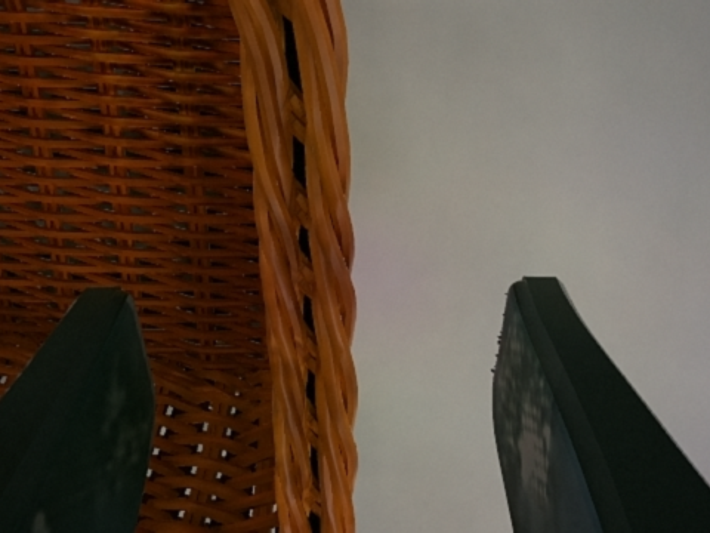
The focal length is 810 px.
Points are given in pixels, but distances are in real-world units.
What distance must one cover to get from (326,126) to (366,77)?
0.327 ft

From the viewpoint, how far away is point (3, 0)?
20.8cm

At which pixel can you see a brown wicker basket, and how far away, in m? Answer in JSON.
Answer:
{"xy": [287, 375], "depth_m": 0.130}

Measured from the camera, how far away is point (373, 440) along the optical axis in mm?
257

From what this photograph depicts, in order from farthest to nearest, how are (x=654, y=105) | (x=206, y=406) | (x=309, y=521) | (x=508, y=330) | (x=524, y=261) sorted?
(x=206, y=406)
(x=524, y=261)
(x=654, y=105)
(x=309, y=521)
(x=508, y=330)

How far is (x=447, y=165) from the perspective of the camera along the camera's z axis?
20.9 cm

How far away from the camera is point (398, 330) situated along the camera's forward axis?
9.29 inches

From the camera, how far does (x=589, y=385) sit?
0.262 feet

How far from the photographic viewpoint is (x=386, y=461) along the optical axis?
0.259 m

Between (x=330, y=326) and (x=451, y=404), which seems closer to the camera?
(x=330, y=326)

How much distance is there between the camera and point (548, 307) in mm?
91

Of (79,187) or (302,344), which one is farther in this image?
(79,187)

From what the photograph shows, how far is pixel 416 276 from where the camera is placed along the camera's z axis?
0.226m

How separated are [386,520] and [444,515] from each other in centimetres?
2.0

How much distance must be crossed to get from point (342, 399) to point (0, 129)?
0.491 feet

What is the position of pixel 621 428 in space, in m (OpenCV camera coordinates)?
(0.025, 0.015, 0.075)

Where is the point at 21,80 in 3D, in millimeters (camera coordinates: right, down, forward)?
(-89, -49, 214)

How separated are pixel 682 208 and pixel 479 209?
0.050m
